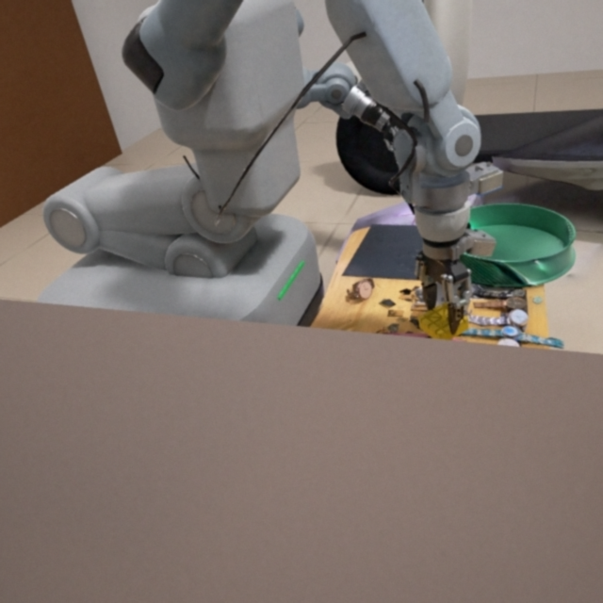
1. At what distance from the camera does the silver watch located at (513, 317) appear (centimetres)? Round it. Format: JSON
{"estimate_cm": 92}
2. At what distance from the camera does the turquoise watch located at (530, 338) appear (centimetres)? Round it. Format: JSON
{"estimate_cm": 89}
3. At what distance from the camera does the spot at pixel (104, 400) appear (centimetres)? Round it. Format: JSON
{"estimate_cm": 52}
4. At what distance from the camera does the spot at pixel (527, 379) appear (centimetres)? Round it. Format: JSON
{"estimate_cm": 46}
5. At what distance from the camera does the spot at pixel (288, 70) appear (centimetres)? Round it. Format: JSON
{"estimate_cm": 101}
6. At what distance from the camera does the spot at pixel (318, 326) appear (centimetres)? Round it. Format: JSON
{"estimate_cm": 101}
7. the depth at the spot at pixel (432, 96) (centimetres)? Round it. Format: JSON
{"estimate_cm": 62}
